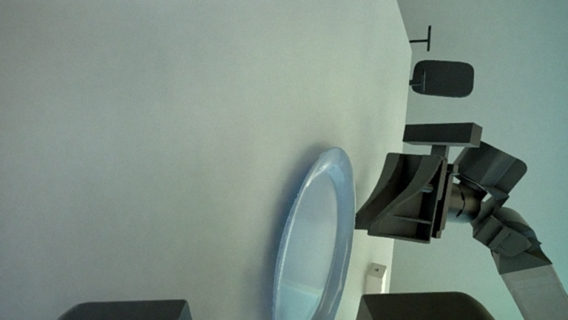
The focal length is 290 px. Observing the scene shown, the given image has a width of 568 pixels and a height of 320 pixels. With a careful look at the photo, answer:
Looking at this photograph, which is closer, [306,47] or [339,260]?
[306,47]

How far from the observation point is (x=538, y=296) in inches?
14.18

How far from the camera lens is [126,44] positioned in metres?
0.085

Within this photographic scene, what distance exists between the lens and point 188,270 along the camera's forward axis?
11.7cm

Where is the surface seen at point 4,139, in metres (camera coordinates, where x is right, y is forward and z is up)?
(-0.061, 0.063, 0.004)

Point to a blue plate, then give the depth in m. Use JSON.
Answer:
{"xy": [305, 263], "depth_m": 0.224}

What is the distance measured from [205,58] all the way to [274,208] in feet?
0.317

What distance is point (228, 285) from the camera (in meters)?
0.142

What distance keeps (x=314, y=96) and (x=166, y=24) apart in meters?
0.135

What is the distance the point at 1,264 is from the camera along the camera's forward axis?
2.53 inches

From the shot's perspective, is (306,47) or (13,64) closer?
(13,64)

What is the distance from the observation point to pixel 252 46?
0.461ft

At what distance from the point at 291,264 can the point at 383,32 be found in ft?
1.228

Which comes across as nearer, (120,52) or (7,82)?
(7,82)

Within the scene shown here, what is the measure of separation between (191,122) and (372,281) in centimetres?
46.2

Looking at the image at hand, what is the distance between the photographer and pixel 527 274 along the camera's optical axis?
357 millimetres

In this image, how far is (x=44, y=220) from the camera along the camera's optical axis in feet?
0.233

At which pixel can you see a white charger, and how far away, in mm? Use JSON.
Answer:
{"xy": [371, 276], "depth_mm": 477}

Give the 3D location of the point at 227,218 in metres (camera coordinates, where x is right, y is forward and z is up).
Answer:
(-0.027, 0.136, -0.027)
